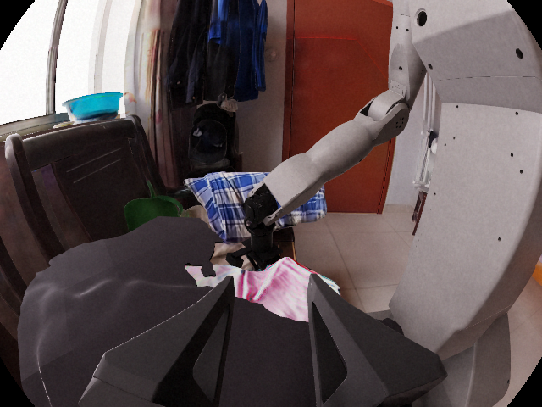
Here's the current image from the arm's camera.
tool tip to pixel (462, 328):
28 cm
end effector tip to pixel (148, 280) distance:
20 cm
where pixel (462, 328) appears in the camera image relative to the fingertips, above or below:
below
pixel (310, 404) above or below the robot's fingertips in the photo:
below
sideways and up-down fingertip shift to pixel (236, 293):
left 5 cm and down 12 cm
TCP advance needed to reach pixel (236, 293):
11 cm
